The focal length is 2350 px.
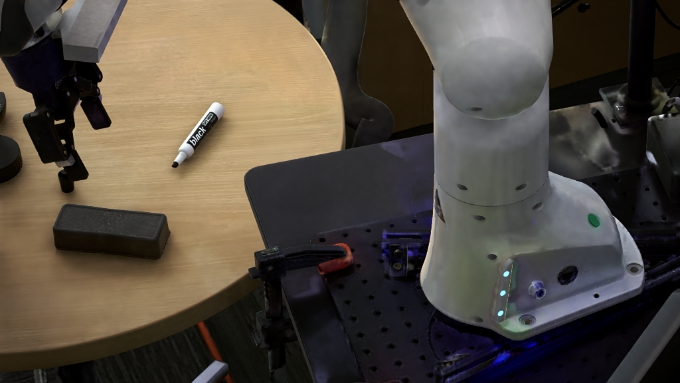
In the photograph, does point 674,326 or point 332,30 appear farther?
point 332,30

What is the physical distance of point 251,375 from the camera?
3.456 m

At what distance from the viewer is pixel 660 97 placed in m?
2.646

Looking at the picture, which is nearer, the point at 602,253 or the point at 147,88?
the point at 602,253

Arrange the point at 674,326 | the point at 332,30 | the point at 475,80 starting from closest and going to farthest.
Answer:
the point at 674,326, the point at 475,80, the point at 332,30

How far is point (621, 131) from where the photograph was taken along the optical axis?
2.630 m

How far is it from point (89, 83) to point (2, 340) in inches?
11.74

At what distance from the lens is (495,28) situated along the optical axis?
6.752 ft

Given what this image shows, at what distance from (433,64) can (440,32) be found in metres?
0.035

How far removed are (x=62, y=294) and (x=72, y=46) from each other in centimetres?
34.9

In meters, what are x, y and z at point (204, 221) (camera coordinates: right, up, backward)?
(-0.156, -0.034, -2.714)

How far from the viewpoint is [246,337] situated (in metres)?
3.517

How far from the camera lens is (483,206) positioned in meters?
2.248

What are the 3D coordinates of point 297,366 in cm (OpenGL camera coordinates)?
(-6.3, -25.7, -346.7)

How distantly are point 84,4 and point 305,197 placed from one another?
1.061 ft

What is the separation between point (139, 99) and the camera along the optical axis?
9.484ft

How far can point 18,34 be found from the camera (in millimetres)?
2288

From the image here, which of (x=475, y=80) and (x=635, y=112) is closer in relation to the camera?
(x=475, y=80)

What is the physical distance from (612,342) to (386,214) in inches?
12.42

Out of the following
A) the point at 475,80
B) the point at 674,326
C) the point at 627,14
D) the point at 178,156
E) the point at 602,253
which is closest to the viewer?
the point at 674,326

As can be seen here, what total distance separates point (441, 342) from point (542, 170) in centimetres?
22.3

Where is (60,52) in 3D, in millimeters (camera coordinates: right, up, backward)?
(-293, 146, -2468)

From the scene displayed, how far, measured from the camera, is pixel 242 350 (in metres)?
3.496
